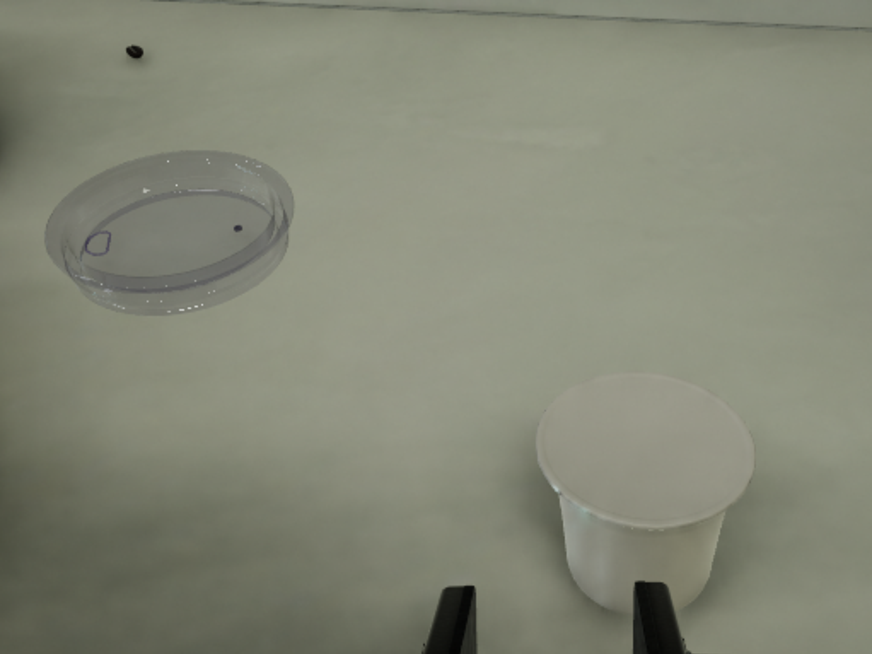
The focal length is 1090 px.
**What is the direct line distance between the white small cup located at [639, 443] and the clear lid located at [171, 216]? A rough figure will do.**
22 centimeters

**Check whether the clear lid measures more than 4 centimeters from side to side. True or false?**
true

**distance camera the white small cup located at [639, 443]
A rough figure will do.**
25 centimeters

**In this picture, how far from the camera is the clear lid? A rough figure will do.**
38 centimeters

